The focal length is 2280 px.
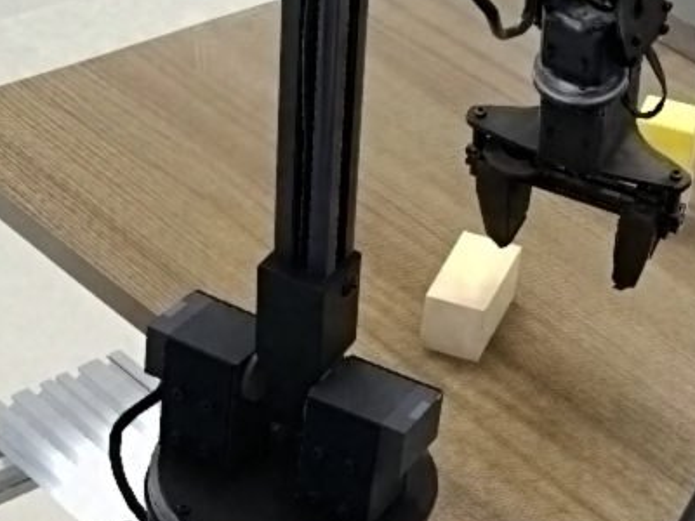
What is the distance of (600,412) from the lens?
3.369 feet

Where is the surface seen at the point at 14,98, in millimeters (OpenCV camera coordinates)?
(-173, -84, 1211)

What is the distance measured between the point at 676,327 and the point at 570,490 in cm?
14.4

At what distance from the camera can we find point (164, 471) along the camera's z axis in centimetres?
79.6

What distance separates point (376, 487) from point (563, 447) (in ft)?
0.811

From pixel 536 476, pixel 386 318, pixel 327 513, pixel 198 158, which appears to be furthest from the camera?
pixel 198 158

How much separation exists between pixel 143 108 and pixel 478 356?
266 mm

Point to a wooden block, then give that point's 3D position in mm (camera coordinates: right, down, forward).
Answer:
(454, 303), at (49, 19, 1037)

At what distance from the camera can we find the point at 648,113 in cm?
94.9

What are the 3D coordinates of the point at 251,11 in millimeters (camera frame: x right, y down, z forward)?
(-55, -142, 1317)

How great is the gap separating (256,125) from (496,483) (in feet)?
1.008

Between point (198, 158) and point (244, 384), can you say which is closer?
point (244, 384)

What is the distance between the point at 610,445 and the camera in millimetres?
1007

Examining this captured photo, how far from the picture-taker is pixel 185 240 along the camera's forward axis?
111.3 centimetres

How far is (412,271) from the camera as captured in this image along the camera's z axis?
1.109 meters

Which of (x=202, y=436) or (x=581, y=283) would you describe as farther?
(x=581, y=283)

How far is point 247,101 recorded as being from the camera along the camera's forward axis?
1231 millimetres

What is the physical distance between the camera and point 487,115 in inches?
38.99
